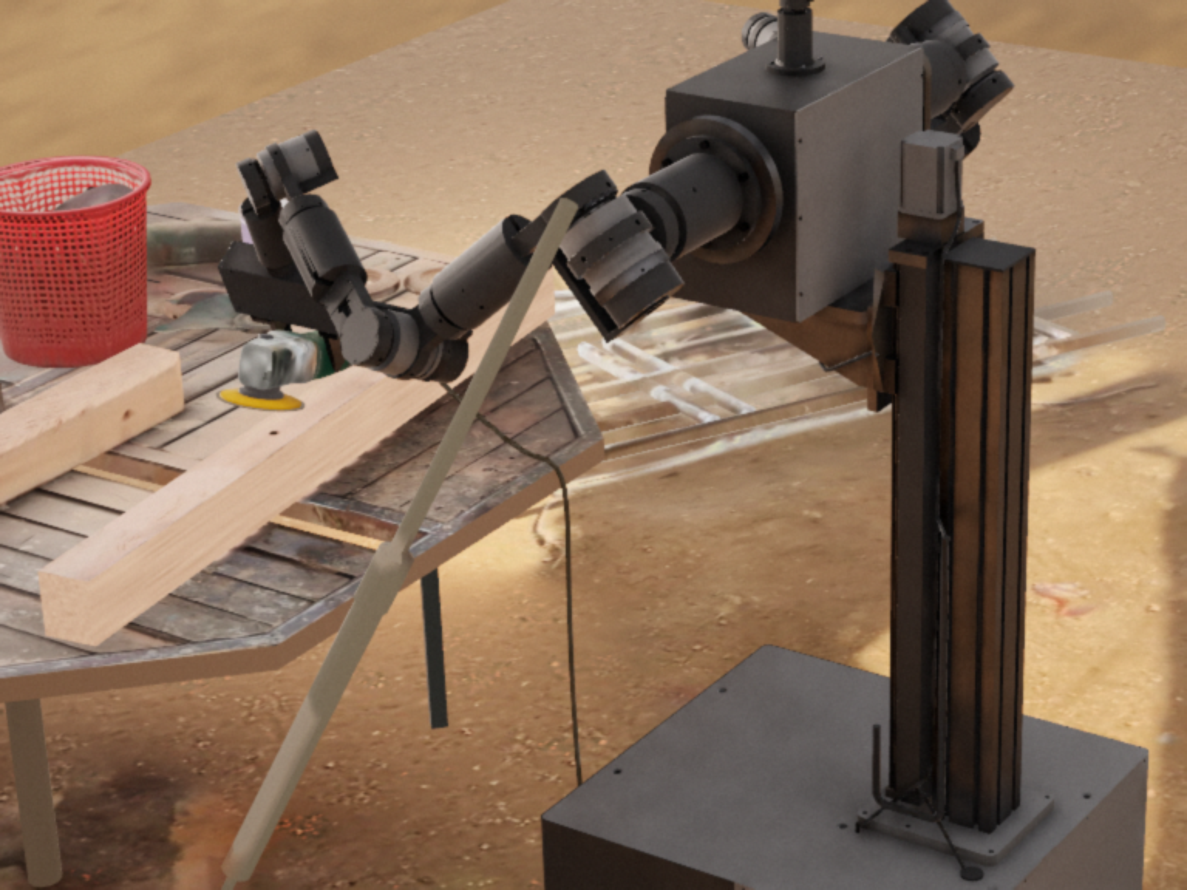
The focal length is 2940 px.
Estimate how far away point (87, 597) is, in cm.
321.8
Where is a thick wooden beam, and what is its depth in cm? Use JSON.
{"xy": [119, 393], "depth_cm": 374.1}
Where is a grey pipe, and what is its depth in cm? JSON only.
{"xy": [260, 822], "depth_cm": 315.8}
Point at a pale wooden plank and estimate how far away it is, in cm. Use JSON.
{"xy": [223, 496], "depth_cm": 342.8}
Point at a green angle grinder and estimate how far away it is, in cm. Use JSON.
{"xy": [260, 363], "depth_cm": 347.5}
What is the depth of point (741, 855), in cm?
353.3
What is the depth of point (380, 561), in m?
3.02
